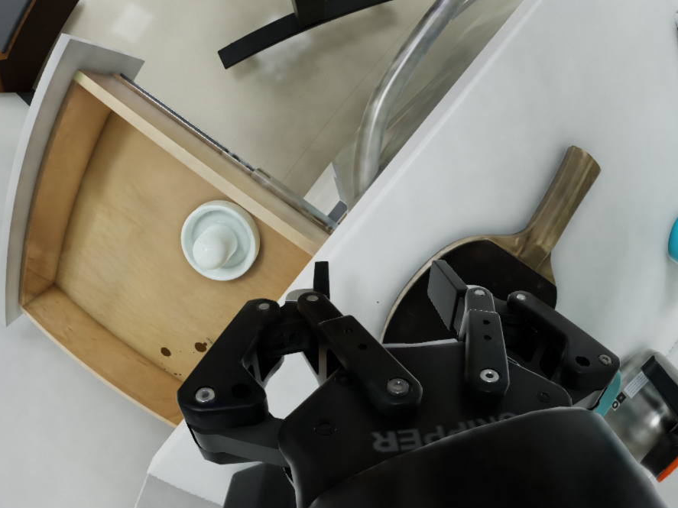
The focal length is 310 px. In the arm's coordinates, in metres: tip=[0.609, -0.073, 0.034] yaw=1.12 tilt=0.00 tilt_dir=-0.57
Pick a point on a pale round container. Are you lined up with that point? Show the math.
Pale round container: at (227, 236)
Spot straight below the gripper: (367, 243)
Gap right in the image: about -0.144 m
Gap up in the image: about -0.043 m, ignoring height (the point only appears above the landing spot because of the viewpoint)
Image right, in the arm's axes = (cos(yaw), sin(yaw)) = (cos(1.12), sin(1.12)) = (0.436, 0.900)
Image up, in the arm's axes = (-sin(yaw), cos(yaw)) = (-0.900, 0.436)
Move = gap right * image right + gap up * image up = -0.144 * (0.436, 0.900) + (-0.043) * (-0.900, 0.436) = (-0.024, -0.148) m
Target = tip + move = (0.609, -0.073) + (-0.024, -0.148) = (0.585, -0.221) m
Length of the move = sqrt((-0.024)^2 + (-0.148)^2) = 0.150 m
Lined up (within 0.02 m)? 0.150 >= 0.02, so no
